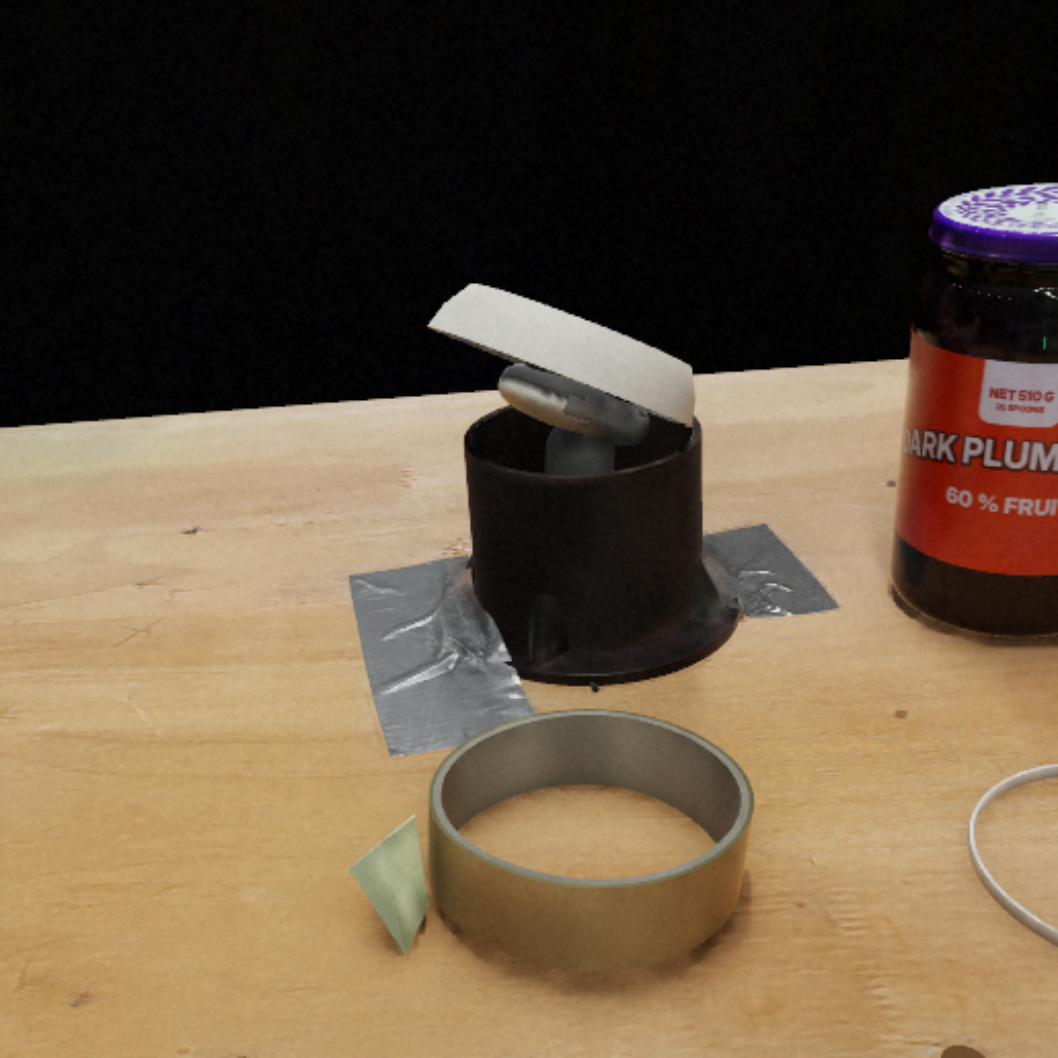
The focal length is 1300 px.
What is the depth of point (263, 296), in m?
0.90
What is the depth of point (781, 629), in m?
0.44
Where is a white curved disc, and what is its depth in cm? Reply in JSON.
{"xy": [555, 376], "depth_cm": 41.5}
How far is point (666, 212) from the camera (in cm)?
90.5
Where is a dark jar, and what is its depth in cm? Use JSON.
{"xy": [989, 348], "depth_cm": 38.0}
